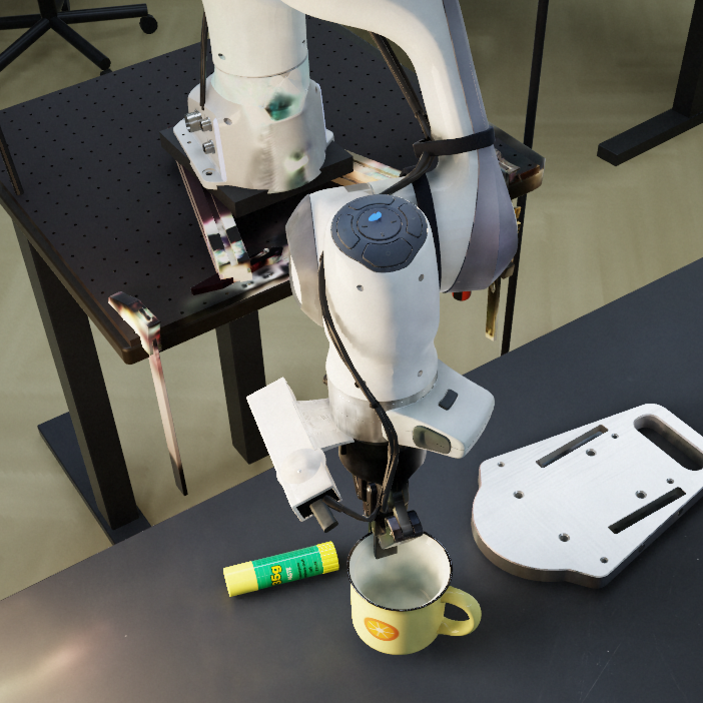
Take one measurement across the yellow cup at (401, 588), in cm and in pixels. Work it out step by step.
Actual size ≈ 9.8 cm
Endpoints: (351, 606), (452, 571)
Size in the image = √((452 - 351)² + (606 - 571)²) = 107 px
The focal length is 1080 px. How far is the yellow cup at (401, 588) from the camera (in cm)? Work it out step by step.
Distance = focal length · actual size / size in the image = 1080 · 9.8 / 107 = 98.9 cm
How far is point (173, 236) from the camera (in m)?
1.35
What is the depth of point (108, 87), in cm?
161.7
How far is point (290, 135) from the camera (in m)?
1.29
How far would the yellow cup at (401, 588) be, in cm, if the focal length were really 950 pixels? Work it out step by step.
Distance = focal length · actual size / size in the image = 950 · 9.8 / 107 = 87.0 cm
